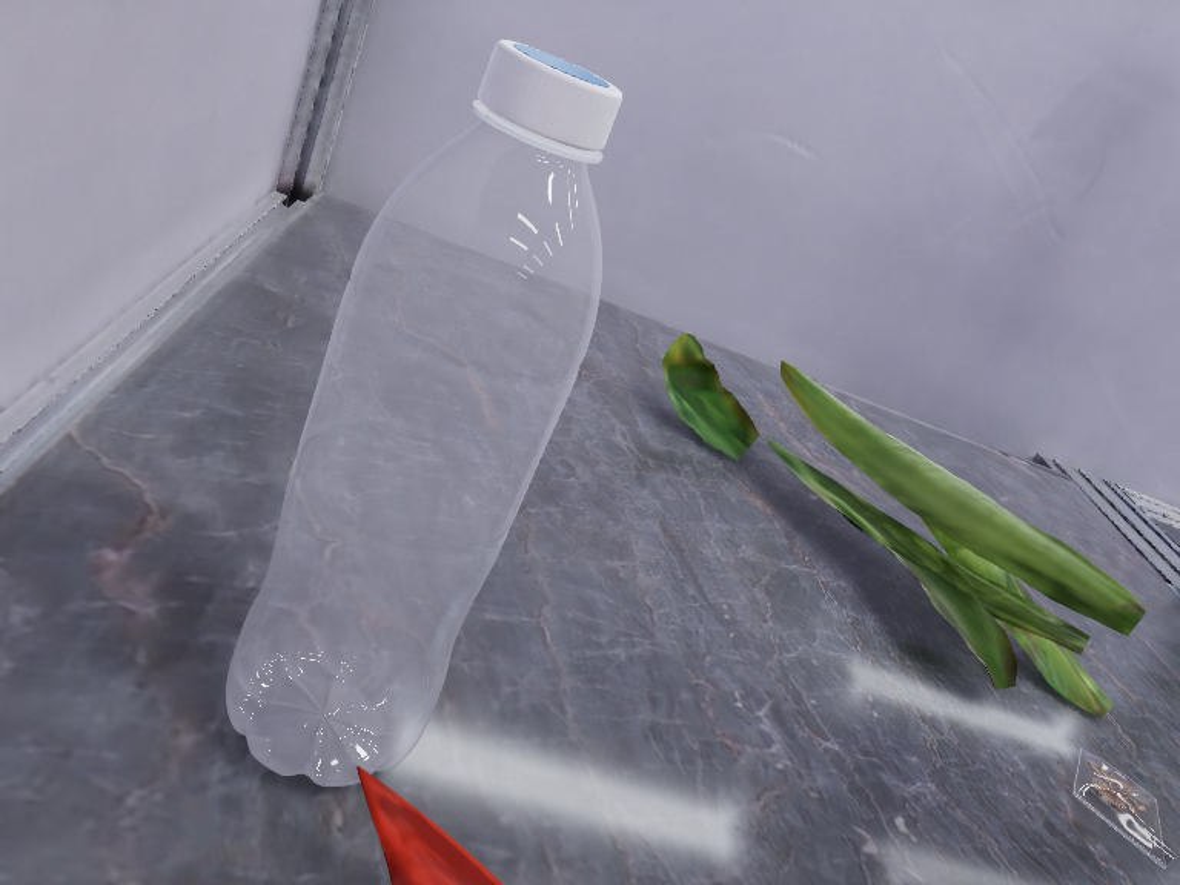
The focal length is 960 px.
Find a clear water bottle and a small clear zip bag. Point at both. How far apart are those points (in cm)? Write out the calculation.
Clear water bottle: at (457, 361), depth: about 21.3 cm
Small clear zip bag: at (1096, 790), depth: about 41.7 cm
Difference across the image: about 30.1 cm
Depth difference = 41.7 - 21.3 = 20.4 cm
Straight-line distance = sqrt(difference across the image^2 + depth difference^2) = sqrt(30.1^2 + 20.4^2) = 36.4 cm
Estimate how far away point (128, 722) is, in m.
0.273
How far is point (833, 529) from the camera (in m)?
0.579
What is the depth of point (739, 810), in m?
0.340
